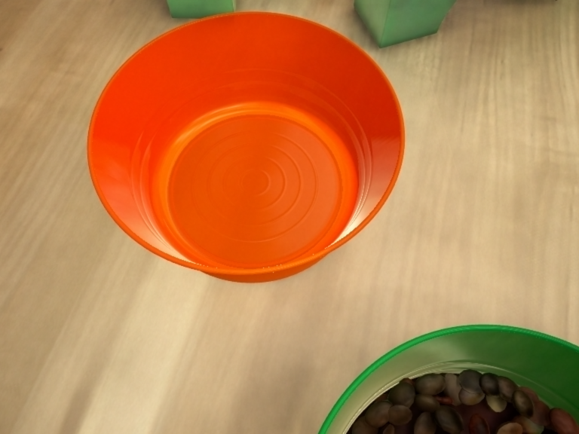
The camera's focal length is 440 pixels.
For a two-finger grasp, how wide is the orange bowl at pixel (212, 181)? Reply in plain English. To grasp the orange bowl at pixel (212, 181), the gripper must open about 12.0 centimeters.
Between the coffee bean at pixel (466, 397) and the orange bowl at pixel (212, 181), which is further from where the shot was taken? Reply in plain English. Between the orange bowl at pixel (212, 181) and the coffee bean at pixel (466, 397), the more distant from the lens is the orange bowl.
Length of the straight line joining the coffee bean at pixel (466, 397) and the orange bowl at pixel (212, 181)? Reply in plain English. The segment joining the coffee bean at pixel (466, 397) and the orange bowl at pixel (212, 181) has a length of 13.7 centimeters.
